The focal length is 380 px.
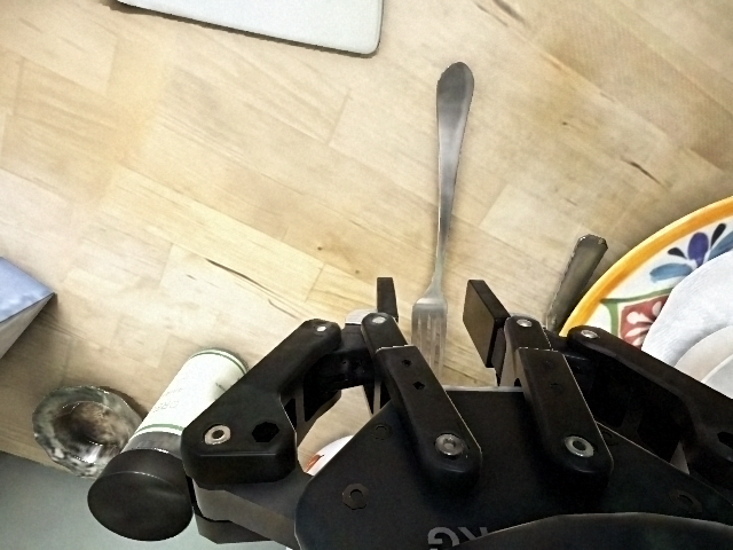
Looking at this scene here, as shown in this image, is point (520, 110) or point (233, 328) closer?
point (520, 110)

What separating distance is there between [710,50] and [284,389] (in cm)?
28.3

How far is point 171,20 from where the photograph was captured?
20.0cm

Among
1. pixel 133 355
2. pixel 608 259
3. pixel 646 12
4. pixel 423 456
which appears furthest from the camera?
pixel 133 355

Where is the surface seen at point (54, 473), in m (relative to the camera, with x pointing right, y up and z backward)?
(-0.269, -0.171, -0.327)

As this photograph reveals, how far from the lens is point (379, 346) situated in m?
0.111

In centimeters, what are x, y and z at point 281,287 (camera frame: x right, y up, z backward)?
(-5.9, -0.8, -26.1)

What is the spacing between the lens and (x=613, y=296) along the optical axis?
0.813ft

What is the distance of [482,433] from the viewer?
0.085m

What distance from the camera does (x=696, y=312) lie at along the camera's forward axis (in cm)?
26.2

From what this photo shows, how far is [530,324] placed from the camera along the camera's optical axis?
126 mm

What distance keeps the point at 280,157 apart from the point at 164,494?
18.7 centimetres

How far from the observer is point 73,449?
0.302 m

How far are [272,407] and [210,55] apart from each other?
202 millimetres

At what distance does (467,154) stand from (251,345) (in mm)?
198

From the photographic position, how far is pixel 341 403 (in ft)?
0.989

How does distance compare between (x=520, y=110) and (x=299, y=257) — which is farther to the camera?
(x=299, y=257)
